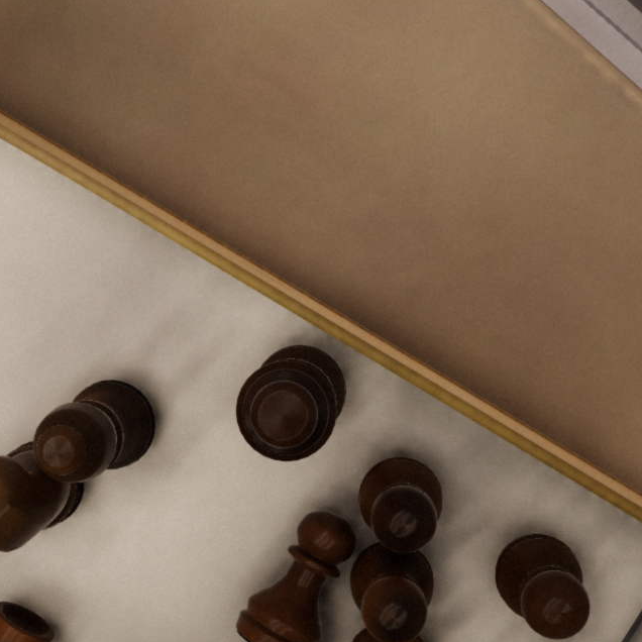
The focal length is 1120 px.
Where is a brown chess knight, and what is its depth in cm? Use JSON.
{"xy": [15, 507], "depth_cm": 19.2}
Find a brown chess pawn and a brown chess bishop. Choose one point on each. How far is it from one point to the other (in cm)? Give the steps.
Brown chess pawn: pixel (385, 598), depth: about 19.5 cm
Brown chess bishop: pixel (124, 425), depth: about 21.2 cm
Difference in the image plane: about 5.5 cm
Depth difference = 21.2 - 19.5 = 1.7 cm
Total distance = sqrt(difference in the image plane^2 + depth difference^2) = sqrt(5.5^2 + 1.7^2) = 5.8 cm
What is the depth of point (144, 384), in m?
0.23
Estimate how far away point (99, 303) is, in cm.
22.5
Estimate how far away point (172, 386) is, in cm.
22.5
